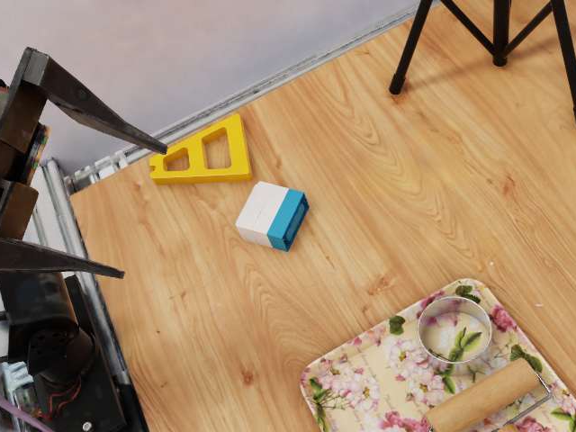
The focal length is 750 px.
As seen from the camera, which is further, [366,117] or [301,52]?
[301,52]

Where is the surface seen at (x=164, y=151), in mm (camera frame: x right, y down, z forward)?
(-89, -46, 541)

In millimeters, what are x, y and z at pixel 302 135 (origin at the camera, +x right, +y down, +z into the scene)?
(18, -101, 940)

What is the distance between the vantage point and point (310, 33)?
1.04m

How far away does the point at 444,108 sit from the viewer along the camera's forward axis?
913 millimetres

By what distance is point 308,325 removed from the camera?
2.631ft

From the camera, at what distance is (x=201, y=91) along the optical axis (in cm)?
104.0

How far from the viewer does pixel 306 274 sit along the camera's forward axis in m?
0.83

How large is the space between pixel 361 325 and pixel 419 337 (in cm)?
8.0

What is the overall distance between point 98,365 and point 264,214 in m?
0.24

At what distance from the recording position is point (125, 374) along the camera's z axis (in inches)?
32.22

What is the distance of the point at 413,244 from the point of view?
82.5 cm

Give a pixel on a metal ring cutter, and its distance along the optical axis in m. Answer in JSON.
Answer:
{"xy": [457, 306], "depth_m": 0.756}

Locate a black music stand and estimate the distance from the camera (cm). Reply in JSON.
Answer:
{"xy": [502, 11], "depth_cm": 84.5}

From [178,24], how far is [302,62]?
0.596ft

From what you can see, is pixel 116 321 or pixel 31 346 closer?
pixel 31 346

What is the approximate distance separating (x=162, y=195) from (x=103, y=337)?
0.19 meters

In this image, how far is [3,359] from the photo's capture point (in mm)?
711

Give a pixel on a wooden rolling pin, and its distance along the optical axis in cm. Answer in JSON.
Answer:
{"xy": [461, 407], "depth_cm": 68.7}

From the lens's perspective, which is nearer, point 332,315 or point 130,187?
point 332,315
